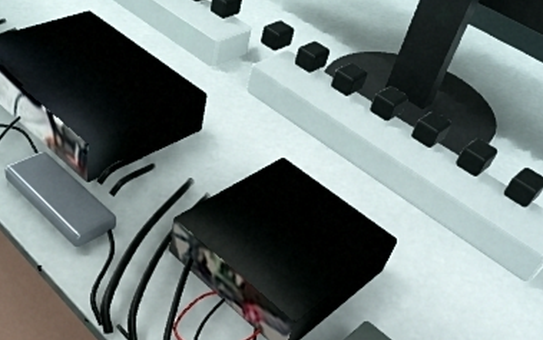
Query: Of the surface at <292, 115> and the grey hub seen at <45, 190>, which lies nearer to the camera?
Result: The grey hub seen at <45, 190>.
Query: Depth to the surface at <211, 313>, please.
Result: 45.3 centimeters.
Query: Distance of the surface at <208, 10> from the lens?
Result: 75.1 centimeters.
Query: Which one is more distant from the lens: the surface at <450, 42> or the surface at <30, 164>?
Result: The surface at <450, 42>.
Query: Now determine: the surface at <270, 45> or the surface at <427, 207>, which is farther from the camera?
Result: The surface at <270, 45>.
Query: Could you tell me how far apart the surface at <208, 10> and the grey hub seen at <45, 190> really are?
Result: 33.7 centimeters.
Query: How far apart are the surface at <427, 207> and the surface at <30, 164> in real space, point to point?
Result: 35.3 centimeters.
